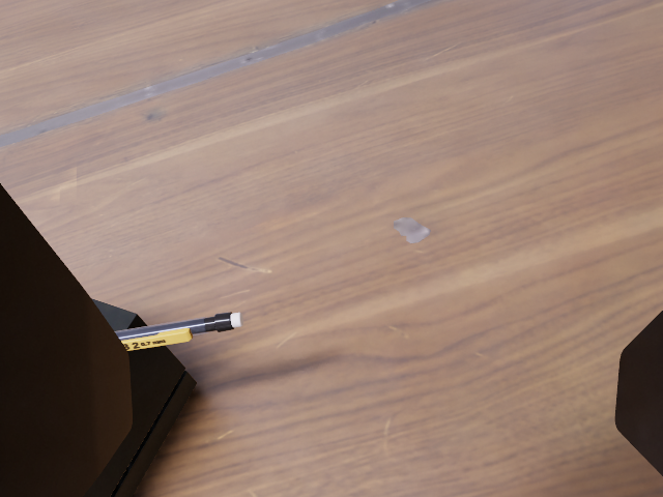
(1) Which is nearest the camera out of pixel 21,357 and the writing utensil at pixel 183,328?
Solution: pixel 21,357
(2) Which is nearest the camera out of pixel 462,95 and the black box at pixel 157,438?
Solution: black box at pixel 157,438
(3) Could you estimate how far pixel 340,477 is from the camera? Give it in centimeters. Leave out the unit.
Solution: 30.3
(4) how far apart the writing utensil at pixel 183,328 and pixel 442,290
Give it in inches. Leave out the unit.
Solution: 6.0
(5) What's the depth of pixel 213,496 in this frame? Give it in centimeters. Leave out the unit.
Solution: 31.0
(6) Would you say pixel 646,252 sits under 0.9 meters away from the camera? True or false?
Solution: True.
